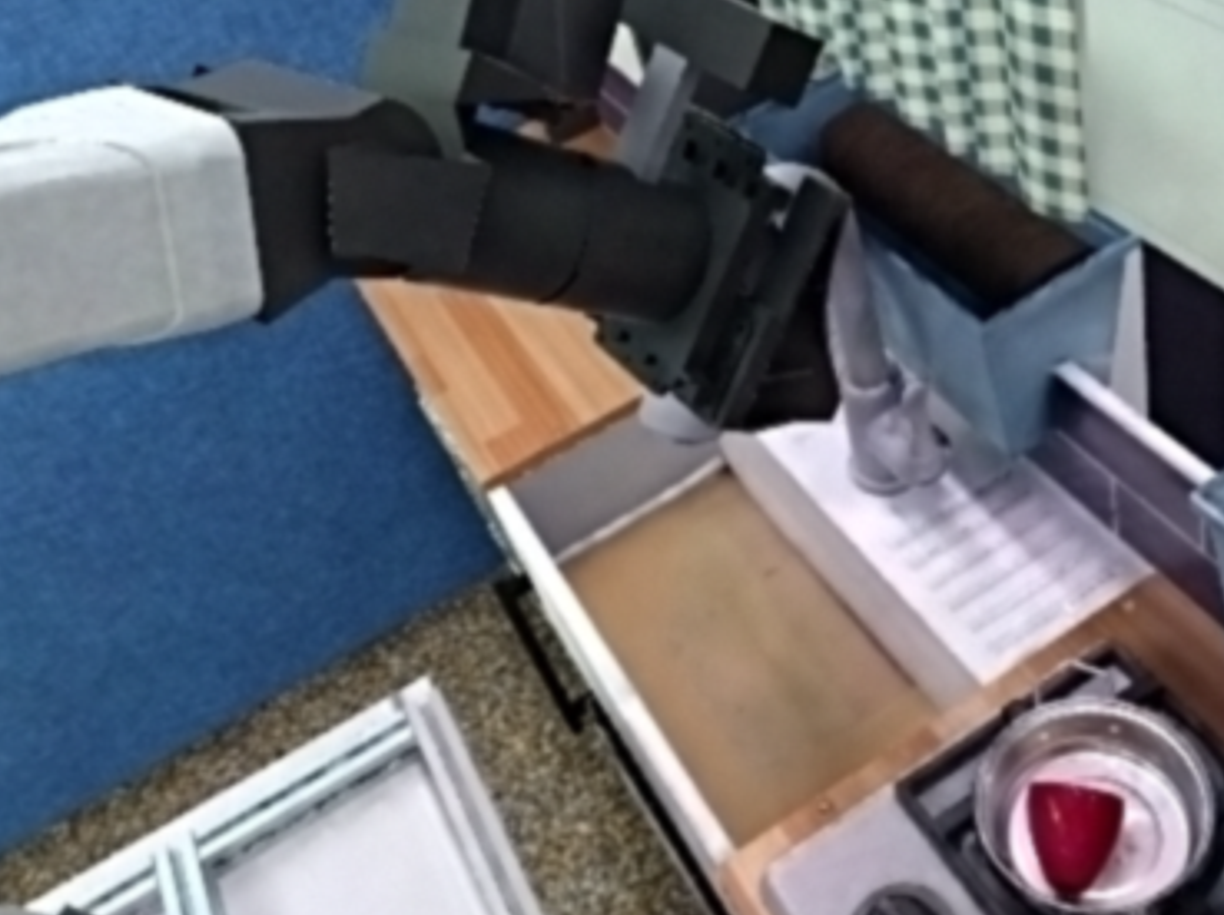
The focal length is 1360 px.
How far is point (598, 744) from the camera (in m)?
1.344
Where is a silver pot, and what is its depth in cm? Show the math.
Position in the image: (1086, 727)
Opposite edges: (1021, 716), (1171, 901)
Size in the image = √((1171 - 1021)² + (901 - 716)²) = 238 px
True size ≈ 9.6 cm
Distance from the camera = focal length × true size / size in the image = 1360 × 9.6 / 238 = 54.9 cm
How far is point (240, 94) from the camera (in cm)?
38.7
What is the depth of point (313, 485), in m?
1.324
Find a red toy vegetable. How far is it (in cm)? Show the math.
Position in the image: (1056, 810)
Opposite edges: (1074, 785), (1074, 895)
Size in the image = 895 - 785 = 110 px
True size ≈ 4.4 cm
Distance from the camera = focal length × true size / size in the image = 1360 × 4.4 / 110 = 54.4 cm
